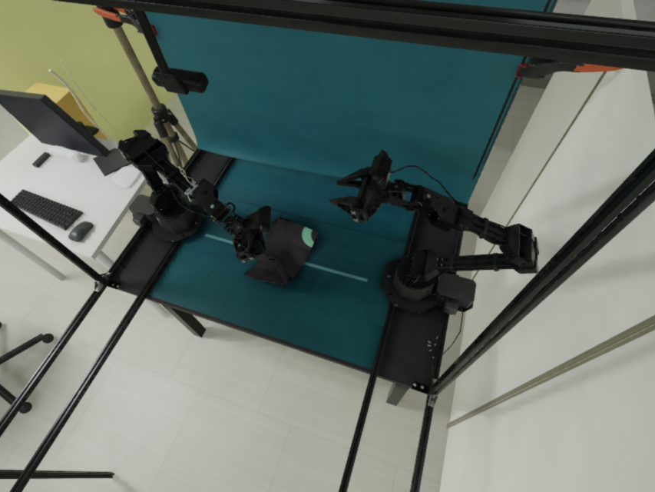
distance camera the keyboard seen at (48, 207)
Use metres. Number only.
1.53

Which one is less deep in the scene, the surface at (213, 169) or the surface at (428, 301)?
surface at (428, 301)

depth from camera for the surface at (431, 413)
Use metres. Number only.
1.02

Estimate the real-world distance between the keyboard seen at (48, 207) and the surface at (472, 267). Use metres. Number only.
1.70

